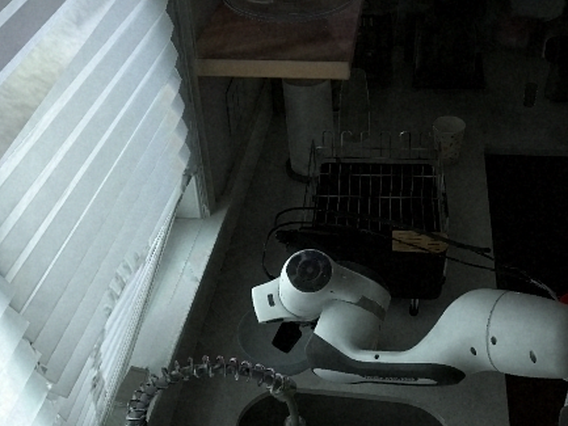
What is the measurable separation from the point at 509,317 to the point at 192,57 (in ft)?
2.622

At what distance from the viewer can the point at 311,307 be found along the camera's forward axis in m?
1.190

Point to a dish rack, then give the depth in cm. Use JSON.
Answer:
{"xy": [403, 205], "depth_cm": 184.0}

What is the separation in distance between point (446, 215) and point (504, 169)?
2.128 feet

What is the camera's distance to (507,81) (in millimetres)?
2387

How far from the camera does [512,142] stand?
2118 millimetres

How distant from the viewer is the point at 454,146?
200.8cm

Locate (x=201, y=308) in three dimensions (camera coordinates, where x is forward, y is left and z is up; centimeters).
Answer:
(162.1, 17.9, -20.7)

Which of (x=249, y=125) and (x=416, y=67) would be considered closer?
(x=249, y=125)

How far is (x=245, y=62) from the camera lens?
4.802 ft

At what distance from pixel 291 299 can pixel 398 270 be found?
0.421m

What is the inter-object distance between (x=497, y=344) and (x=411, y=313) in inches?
25.13

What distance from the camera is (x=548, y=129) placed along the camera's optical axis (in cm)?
216.0

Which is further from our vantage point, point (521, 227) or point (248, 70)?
point (521, 227)

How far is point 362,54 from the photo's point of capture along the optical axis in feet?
7.685

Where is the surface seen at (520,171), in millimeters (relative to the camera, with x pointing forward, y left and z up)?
(2211, -691, 124)

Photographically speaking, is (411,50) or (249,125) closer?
(249,125)

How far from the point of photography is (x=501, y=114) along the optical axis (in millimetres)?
2236
